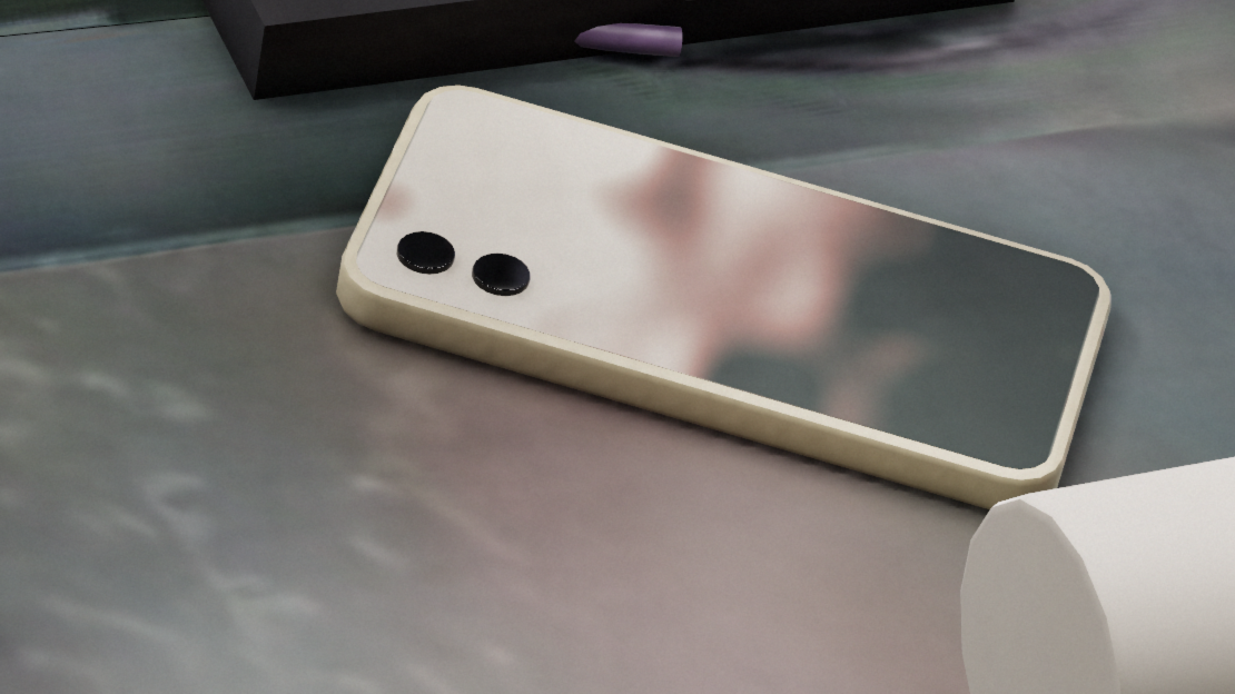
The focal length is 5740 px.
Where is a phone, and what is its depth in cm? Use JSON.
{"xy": [793, 274], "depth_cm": 118.0}
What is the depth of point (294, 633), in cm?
109.2
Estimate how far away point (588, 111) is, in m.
1.227
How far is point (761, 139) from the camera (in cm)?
123.0
